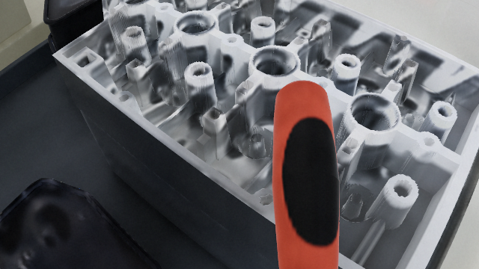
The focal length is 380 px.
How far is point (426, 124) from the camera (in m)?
0.288
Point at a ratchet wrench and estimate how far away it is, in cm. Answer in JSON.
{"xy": [308, 116], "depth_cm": 8.5}
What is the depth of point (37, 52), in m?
0.540
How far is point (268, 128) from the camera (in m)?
0.308
